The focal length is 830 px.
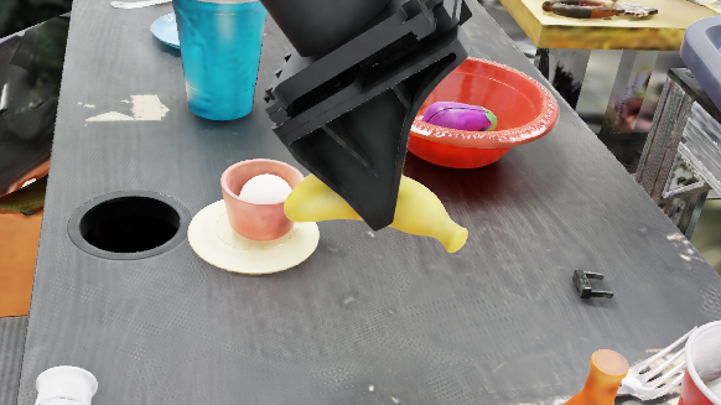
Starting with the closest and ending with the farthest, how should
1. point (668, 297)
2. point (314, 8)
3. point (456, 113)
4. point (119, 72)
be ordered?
1. point (314, 8)
2. point (668, 297)
3. point (456, 113)
4. point (119, 72)

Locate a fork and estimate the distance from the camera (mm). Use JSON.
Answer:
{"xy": [642, 388], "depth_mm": 525}

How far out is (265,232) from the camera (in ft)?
1.937

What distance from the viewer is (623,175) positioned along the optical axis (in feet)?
2.457

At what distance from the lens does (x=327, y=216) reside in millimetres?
445

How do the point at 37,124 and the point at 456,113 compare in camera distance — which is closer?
the point at 456,113

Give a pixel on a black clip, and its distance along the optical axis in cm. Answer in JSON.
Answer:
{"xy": [585, 289], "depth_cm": 59.1}

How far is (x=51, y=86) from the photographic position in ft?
6.030

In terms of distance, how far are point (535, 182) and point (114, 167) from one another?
355 mm

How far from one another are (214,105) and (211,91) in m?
0.016

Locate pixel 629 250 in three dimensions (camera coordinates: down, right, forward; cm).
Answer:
(3.8, 21.2, 65.3)

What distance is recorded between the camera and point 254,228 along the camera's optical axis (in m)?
0.587

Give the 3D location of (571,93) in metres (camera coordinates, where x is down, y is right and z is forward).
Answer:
(-0.186, 0.361, 1.418)

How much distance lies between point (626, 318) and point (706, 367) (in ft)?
0.451

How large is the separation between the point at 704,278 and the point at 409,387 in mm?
268

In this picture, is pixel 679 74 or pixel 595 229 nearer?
pixel 595 229

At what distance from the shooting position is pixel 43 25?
1.881 m

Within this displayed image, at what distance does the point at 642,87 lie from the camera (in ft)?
6.744

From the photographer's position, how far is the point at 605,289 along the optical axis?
1.999ft

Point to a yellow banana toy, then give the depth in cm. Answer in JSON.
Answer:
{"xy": [414, 213], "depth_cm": 43.8}
